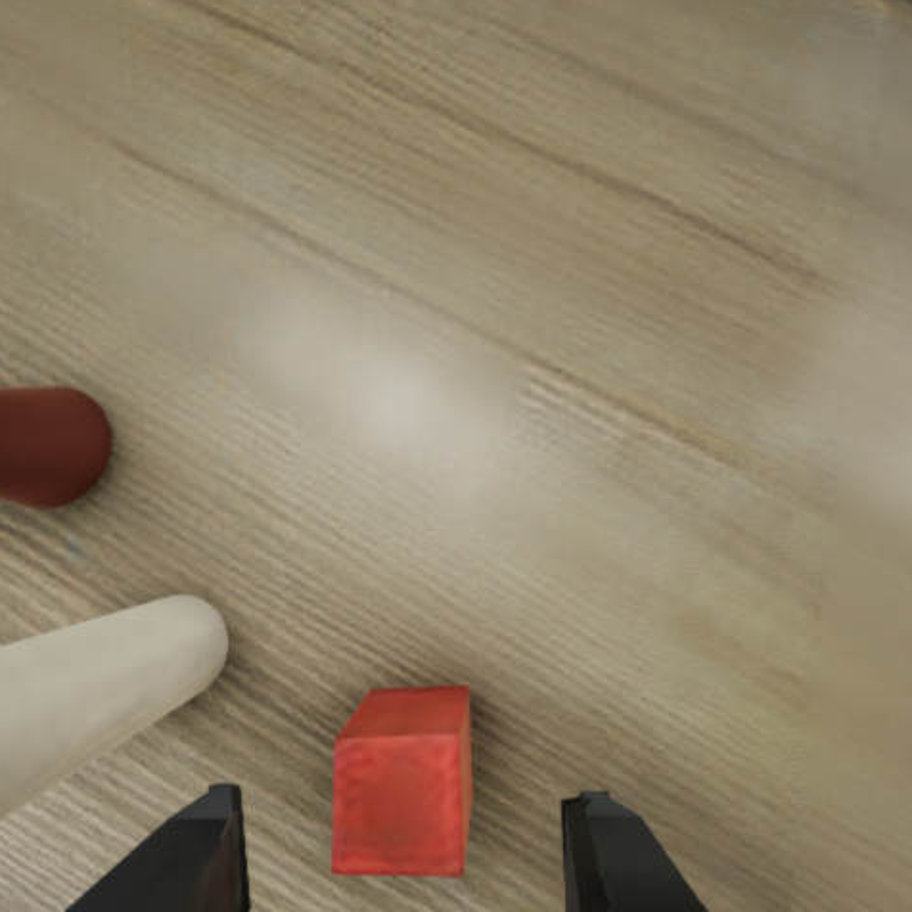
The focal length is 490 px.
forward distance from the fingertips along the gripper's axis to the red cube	3.1 cm.
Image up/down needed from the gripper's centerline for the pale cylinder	Up.
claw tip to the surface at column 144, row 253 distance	17.9 cm.
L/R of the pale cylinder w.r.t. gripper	Left.
